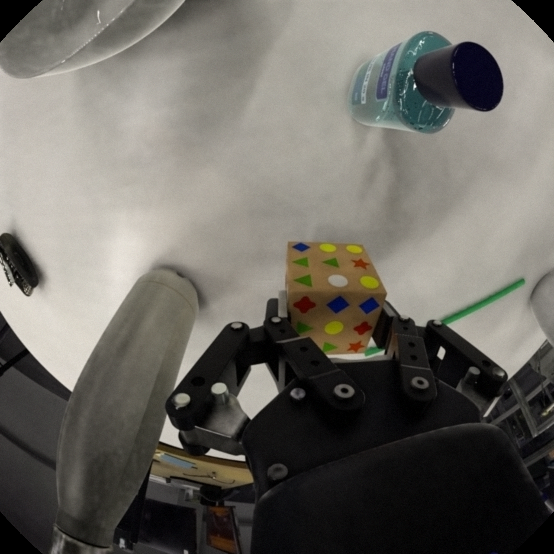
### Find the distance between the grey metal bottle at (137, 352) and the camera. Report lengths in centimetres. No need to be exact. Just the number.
14

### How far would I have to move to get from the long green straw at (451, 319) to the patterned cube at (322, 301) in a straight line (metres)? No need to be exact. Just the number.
0.23

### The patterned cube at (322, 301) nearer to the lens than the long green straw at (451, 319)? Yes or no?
yes

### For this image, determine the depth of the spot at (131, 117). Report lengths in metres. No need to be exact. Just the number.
0.14

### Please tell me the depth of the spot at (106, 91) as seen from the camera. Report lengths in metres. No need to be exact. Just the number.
0.12

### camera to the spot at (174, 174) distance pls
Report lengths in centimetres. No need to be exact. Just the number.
17

